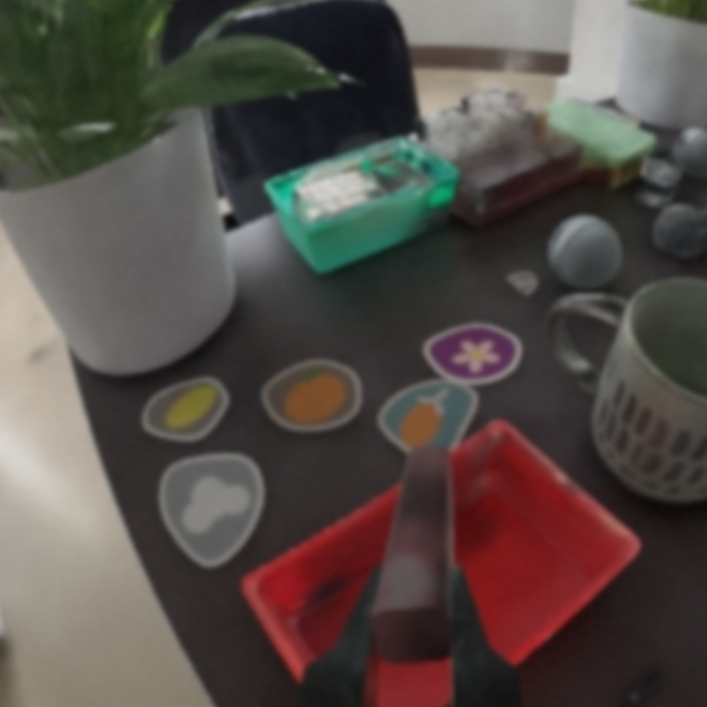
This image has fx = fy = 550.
Given 79 centimetres, is the brown flat case near (498, 192) nearer the camera than that?
=> Yes.
Would you say the potted plant near (650, 77) is behind the grey green patterned mug near (679, 409), depth-wise, from the camera's view?
=> Yes.
Does the dark reddish bar near (414, 638) lie farther from the camera than the sticker near (431, 426)?
=> No.
So how far is the sticker near (431, 426) from the dark reddish bar near (414, 638)? Roughly is fine.
=> Approximately 22 centimetres.
closer to camera: the point at (426, 450) or the point at (383, 538)?
=> The point at (426, 450).
Which would the camera see as farther away: the point at (306, 17) or the point at (667, 240)?
=> The point at (306, 17).
camera distance: the point at (392, 271) less than the point at (340, 619)?
=> No.
